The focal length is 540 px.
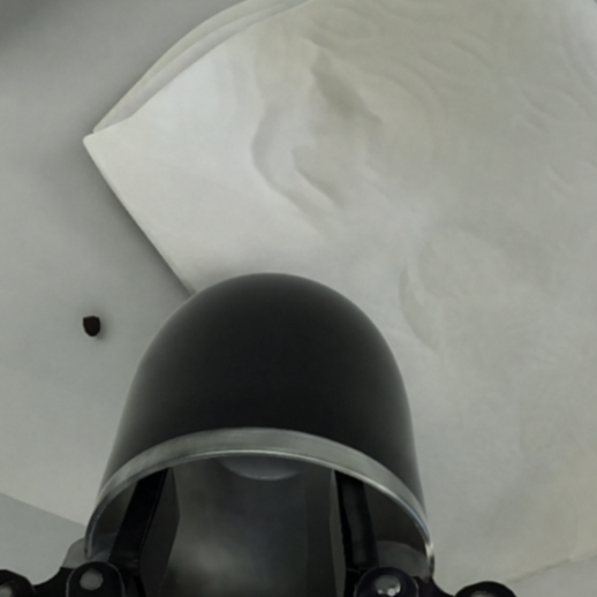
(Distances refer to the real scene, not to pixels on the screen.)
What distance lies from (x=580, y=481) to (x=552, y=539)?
3.5 cm

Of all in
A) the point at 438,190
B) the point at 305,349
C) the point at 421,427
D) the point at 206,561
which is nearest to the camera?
the point at 305,349

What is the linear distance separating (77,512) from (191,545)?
125 millimetres

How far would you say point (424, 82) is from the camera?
0.162 metres

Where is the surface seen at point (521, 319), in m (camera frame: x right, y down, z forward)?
(0.088, 0.007, 0.202)

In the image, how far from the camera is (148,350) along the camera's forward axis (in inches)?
5.82

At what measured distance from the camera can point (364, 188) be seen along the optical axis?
183 millimetres

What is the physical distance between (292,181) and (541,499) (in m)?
0.191

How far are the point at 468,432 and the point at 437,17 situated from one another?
0.163 meters

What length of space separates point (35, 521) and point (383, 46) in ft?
0.855

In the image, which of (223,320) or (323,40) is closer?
(223,320)

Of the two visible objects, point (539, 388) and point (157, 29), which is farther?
point (539, 388)

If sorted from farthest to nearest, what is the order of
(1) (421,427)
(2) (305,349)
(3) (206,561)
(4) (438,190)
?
(1) (421,427), (4) (438,190), (3) (206,561), (2) (305,349)

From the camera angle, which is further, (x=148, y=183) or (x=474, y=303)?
(x=474, y=303)

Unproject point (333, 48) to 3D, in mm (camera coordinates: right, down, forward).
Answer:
(11, -80, 161)

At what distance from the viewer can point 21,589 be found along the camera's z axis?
85mm

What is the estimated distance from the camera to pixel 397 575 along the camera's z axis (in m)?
0.094

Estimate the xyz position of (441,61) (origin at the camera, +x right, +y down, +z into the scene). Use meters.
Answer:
(0.045, -0.076, 0.157)

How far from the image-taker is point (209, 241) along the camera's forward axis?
17.5cm

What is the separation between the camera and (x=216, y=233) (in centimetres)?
17.5

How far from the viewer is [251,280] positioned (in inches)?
6.20

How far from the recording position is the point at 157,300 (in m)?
0.204

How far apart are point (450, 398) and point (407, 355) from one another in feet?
0.094
